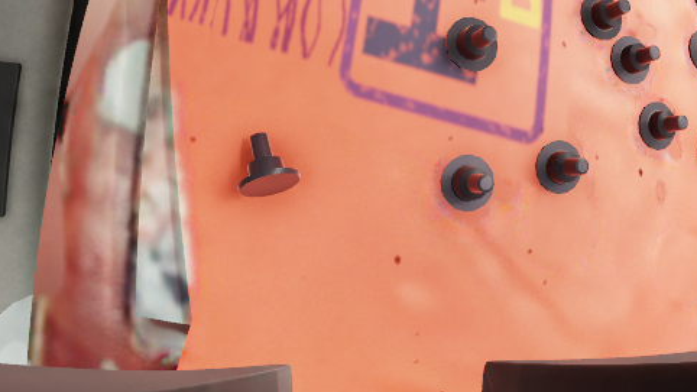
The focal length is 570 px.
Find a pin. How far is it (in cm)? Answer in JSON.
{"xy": [464, 187], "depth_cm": 13.4}
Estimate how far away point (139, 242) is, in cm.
13.1
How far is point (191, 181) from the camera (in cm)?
13.1
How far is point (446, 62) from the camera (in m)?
0.14
